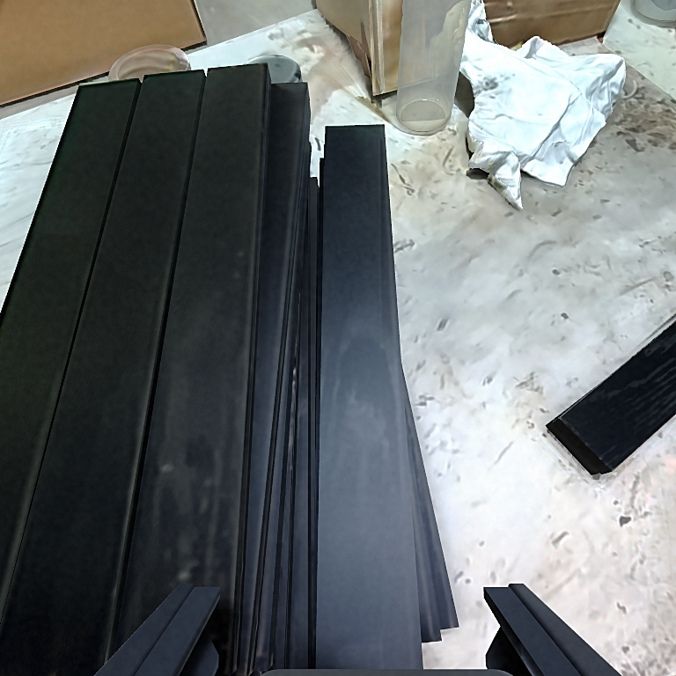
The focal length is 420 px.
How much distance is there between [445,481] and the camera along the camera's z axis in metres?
0.336

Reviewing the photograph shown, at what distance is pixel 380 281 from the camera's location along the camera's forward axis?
0.277m

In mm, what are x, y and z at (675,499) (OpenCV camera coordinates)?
(254, 121, 319)

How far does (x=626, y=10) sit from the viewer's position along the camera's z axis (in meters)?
0.607

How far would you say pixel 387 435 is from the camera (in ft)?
0.767

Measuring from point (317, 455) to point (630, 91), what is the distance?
584mm

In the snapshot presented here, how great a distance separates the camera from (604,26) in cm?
55.3

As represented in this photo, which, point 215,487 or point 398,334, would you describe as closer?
point 215,487

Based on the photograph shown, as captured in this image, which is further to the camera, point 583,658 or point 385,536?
point 385,536

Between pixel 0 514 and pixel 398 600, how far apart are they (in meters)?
0.192

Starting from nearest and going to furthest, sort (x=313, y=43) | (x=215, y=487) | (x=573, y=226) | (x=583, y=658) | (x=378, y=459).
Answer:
(x=583, y=658) → (x=215, y=487) → (x=378, y=459) → (x=573, y=226) → (x=313, y=43)

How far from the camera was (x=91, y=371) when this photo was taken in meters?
0.229

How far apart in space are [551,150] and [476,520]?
38.9cm

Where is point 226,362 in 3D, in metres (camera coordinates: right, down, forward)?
(-0.059, 0.013, 0.226)

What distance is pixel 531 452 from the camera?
1.118ft

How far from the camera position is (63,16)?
0.544 meters

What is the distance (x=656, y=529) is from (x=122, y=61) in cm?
73.5
